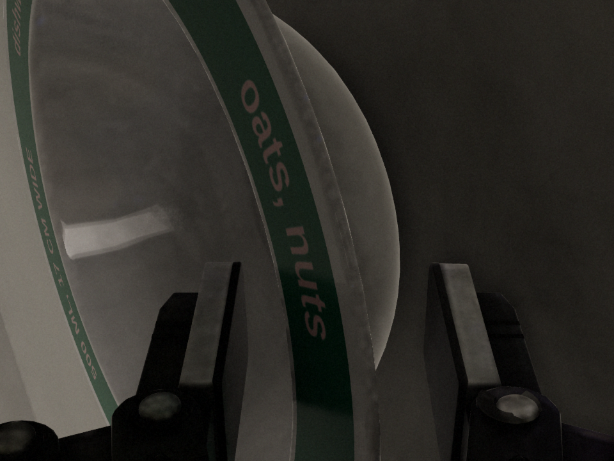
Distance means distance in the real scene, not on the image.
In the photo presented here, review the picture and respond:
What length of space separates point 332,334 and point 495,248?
0.166 ft

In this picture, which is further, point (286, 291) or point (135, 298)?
point (135, 298)

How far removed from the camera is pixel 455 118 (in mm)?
168

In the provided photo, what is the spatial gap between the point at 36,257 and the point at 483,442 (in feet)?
1.361

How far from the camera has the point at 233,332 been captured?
5.70 inches

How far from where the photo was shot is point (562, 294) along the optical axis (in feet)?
0.511

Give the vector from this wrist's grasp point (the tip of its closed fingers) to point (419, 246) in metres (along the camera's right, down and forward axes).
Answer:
(0.018, -0.010, 0.022)

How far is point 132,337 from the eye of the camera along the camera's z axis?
246 millimetres

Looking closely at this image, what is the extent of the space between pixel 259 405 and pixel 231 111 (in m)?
0.106

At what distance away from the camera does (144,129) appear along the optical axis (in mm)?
240

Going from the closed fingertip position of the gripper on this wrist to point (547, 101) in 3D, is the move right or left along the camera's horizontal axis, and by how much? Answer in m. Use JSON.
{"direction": "right", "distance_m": 0.034}

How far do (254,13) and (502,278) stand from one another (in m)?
0.073

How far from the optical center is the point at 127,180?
0.808 ft

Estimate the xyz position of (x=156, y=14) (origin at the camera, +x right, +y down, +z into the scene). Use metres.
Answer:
(-0.035, -0.050, 0.209)

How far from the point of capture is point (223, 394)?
131mm

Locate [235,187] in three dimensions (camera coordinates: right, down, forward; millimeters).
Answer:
(-19, -12, 243)

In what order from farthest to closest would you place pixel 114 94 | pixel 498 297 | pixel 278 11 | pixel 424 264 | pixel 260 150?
pixel 114 94
pixel 278 11
pixel 424 264
pixel 498 297
pixel 260 150

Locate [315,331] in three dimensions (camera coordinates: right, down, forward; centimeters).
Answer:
(0.1, 1.5, 13.4)

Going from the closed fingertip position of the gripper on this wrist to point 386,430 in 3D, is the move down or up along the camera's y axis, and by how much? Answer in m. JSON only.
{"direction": "down", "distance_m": 0.035}

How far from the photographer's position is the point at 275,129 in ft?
0.420

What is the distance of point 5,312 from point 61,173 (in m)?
0.402

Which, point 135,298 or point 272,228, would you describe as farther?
point 135,298

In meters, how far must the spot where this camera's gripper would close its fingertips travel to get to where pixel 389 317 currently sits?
0.015

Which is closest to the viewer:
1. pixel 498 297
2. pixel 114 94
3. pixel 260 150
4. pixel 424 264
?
pixel 260 150

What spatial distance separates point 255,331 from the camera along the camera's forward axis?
0.782 ft

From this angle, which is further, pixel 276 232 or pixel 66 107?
pixel 66 107
